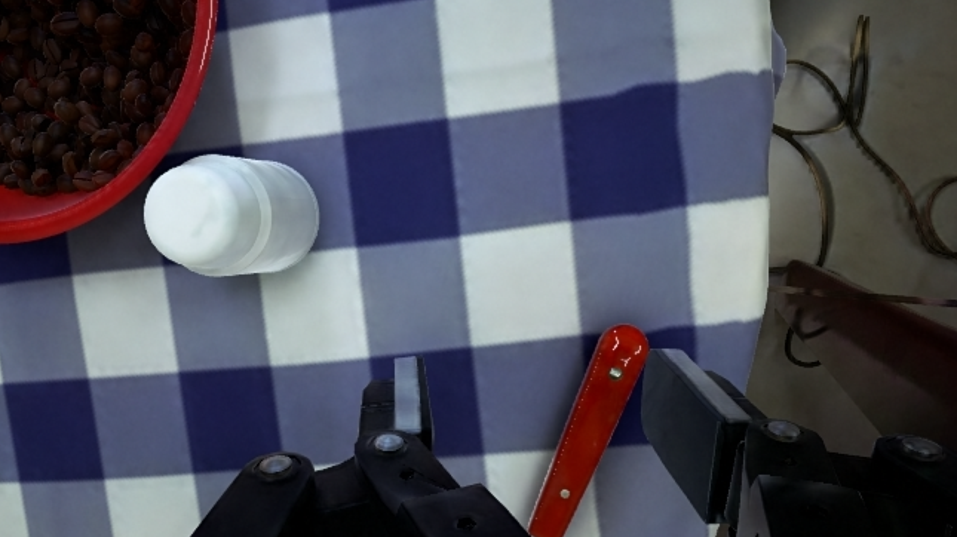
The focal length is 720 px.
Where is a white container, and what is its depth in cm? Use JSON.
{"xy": [229, 208], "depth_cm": 21.3}
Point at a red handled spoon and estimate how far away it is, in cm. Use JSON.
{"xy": [603, 376], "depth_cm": 25.9}
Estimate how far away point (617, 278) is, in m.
0.265
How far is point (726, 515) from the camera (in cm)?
12.9
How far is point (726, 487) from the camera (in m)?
0.133
